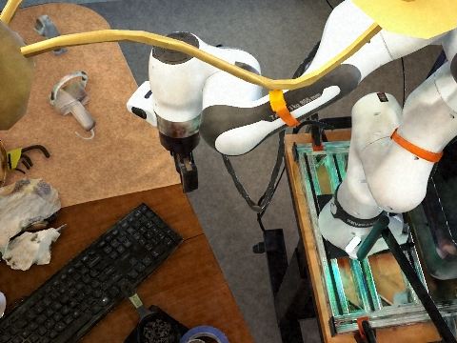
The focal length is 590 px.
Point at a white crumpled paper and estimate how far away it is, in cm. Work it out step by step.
Pixel: (30, 242)
Edges: (31, 232), (41, 264)
Size in the image = √((41 − 31)² + (264 − 232)²) = 34 px
Physical size ≈ 7.2 cm
Distance = focal length × physical size ÷ size in the image = 590 × 7.2 ÷ 34 = 124.9 cm
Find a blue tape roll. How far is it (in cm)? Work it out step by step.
Pixel: (222, 338)
Edges: (184, 334), (223, 334)
Size in the image = 223 − 184 = 39 px
Physical size ≈ 7.8 cm
Distance = focal length × physical size ÷ size in the image = 590 × 7.8 ÷ 39 = 118.0 cm
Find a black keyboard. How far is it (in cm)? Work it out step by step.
Pixel: (116, 260)
Edges: (67, 262), (110, 312)
Size in the image = √((110 − 67)² + (312 − 262)²) = 66 px
Physical size ≈ 14.1 cm
Distance = focal length × physical size ÷ size in the image = 590 × 14.1 ÷ 66 = 126.0 cm
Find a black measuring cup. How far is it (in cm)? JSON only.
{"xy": [143, 315], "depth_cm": 117.8}
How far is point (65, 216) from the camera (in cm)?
132.5
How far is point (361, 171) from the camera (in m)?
1.226
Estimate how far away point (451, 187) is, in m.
1.346
